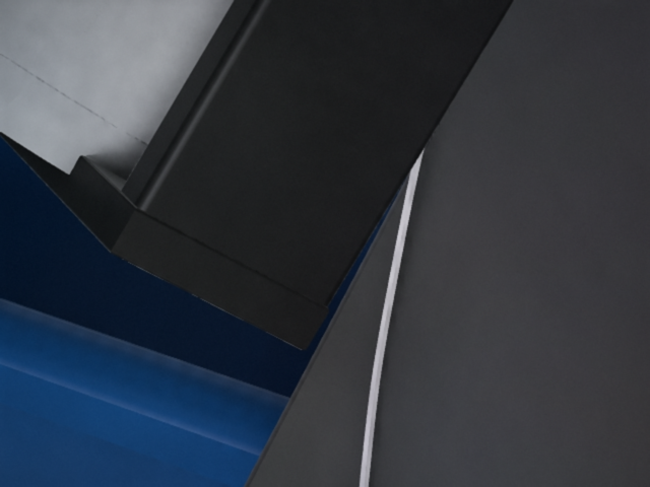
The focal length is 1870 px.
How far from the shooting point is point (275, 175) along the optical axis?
0.248 m

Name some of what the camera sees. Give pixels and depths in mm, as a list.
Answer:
- white wire [400,237]: 421 mm

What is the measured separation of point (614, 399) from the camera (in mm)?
400

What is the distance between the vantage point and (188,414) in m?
0.484

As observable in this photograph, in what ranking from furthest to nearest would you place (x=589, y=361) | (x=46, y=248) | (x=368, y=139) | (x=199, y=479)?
(x=46, y=248) > (x=199, y=479) > (x=589, y=361) > (x=368, y=139)

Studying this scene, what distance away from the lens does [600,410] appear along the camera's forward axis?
0.399 metres

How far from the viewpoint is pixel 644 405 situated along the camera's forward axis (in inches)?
15.72

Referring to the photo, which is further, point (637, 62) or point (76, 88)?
point (637, 62)

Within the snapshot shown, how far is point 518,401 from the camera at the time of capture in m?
0.401

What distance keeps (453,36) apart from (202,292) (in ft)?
0.158

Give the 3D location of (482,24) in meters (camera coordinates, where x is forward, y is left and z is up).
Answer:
(0.252, -0.021, 0.030)

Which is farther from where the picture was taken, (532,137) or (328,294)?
(532,137)

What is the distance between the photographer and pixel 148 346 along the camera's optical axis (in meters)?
0.707

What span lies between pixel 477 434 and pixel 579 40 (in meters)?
0.117

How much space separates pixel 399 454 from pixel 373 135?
0.154 meters

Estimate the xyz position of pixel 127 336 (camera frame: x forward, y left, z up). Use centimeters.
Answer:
(70.9, 7.5, -3.5)

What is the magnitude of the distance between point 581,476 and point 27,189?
1.341 feet

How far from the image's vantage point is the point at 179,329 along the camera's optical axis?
0.711 metres
